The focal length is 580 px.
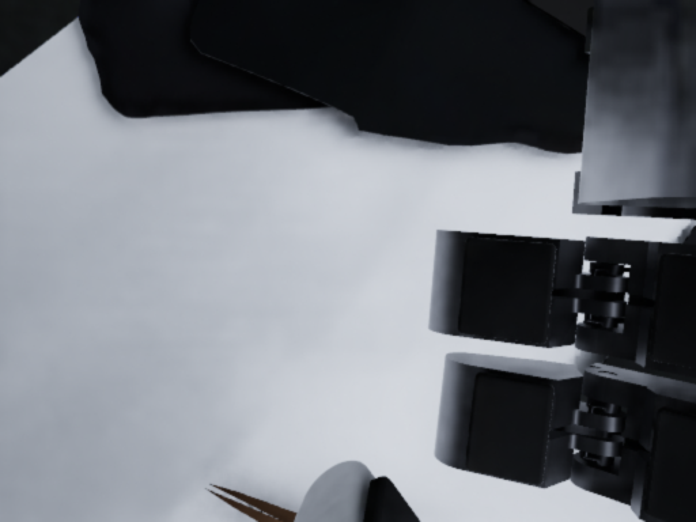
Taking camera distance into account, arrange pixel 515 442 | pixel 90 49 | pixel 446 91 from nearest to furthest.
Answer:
1. pixel 515 442
2. pixel 90 49
3. pixel 446 91

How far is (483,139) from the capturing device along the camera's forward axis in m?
0.219

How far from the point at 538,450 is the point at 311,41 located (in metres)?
0.158

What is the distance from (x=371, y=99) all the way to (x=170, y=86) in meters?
0.070

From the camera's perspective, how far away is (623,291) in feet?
0.397

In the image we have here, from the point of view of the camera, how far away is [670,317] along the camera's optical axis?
107 millimetres

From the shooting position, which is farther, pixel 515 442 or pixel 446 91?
pixel 446 91

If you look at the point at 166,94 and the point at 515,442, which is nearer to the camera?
the point at 515,442

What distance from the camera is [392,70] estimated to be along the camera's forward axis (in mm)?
209

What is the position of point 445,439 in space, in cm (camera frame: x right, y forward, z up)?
(2.1, 12.5, -3.9)

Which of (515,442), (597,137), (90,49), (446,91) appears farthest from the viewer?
(446,91)

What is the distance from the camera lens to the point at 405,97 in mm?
210

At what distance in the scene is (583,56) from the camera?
0.233 meters

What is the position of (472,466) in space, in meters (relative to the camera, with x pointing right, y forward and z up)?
(0.026, 0.120, -0.043)

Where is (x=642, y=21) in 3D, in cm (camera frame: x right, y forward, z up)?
(2.1, 4.1, 1.7)

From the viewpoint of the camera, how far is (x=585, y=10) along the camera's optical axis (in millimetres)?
231

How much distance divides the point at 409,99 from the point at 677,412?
142 millimetres

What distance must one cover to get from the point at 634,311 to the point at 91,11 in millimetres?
194

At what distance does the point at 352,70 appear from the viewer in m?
0.207

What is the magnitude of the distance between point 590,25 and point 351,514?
0.085 metres

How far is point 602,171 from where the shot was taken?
0.049 metres

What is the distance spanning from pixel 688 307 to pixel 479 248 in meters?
0.040

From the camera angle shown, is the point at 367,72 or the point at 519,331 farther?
the point at 367,72
